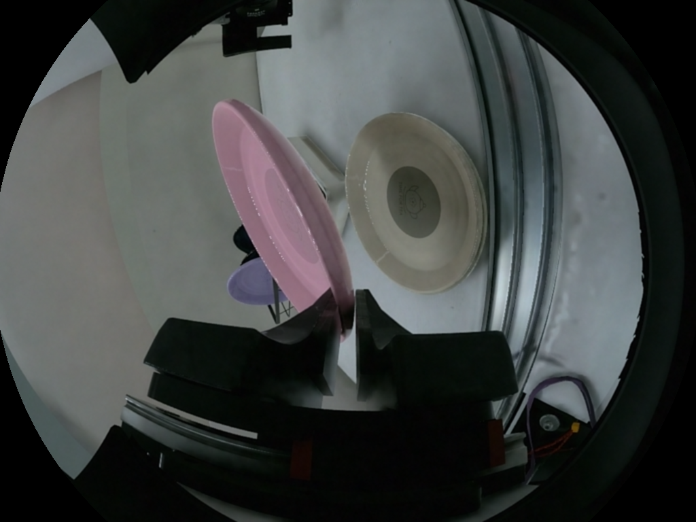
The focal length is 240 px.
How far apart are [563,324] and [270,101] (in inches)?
31.51

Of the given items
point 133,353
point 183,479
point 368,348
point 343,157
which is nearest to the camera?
point 183,479

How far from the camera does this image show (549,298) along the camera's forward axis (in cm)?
17.4

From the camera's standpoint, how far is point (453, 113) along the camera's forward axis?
19.3 cm

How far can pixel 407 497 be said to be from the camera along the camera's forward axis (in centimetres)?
2.2

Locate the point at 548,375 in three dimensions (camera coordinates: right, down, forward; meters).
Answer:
(0.202, 0.115, 0.167)

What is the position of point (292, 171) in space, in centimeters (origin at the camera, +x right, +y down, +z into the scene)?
(-2.1, -3.4, 8.8)

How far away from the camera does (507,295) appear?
0.713 ft

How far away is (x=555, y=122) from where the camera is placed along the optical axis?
0.12 m

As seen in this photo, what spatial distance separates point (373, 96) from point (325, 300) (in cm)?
28.5

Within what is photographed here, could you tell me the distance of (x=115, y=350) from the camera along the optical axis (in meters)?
0.59

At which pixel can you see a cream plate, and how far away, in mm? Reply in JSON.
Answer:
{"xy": [429, 245], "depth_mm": 264}

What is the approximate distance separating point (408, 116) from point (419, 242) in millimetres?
143

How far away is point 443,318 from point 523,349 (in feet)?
0.37

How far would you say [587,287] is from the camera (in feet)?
0.42

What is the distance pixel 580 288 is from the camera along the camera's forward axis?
133 millimetres

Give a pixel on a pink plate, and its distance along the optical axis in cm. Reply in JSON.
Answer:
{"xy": [253, 151], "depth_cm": 17.1}

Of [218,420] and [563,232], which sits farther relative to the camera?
[563,232]

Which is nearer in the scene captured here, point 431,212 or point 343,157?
point 431,212
